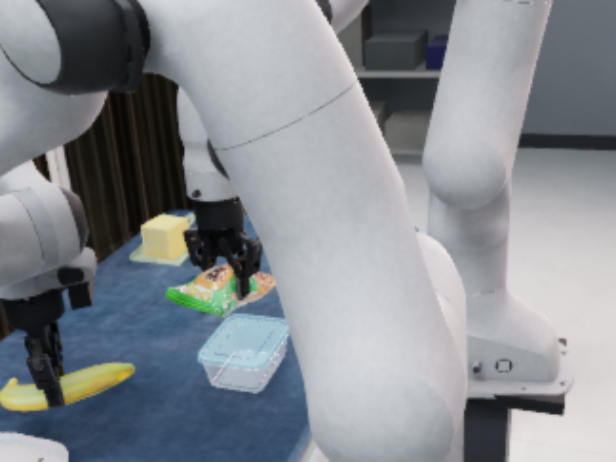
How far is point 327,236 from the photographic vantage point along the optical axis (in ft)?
1.655

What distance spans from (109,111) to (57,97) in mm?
1052

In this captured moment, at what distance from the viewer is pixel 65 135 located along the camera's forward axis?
2.250ft

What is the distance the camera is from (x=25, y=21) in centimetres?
47.5

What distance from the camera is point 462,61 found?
3.087 ft

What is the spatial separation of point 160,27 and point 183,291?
703mm

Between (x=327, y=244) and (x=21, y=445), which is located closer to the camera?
(x=327, y=244)

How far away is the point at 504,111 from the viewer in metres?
0.933

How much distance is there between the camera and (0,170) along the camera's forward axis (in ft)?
2.255

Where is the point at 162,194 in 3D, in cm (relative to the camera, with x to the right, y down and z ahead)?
(-34.9, -8.7, 183.5)

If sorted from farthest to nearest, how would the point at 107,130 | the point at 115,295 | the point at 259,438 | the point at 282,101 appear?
the point at 107,130
the point at 115,295
the point at 259,438
the point at 282,101

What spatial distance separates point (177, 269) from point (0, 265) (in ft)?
2.466

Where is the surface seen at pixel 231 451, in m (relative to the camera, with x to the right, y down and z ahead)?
(-0.102, 0.292, 1.012)

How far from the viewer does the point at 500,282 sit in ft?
3.498

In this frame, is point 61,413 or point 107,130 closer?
point 61,413

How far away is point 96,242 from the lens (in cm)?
169.1

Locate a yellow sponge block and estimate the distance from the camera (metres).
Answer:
[168,234], 1.551 metres

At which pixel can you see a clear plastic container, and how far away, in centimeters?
(240, 381), 112.1 centimeters

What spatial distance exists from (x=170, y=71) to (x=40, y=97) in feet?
0.586

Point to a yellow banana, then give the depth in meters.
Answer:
[73,392], 1.013 meters
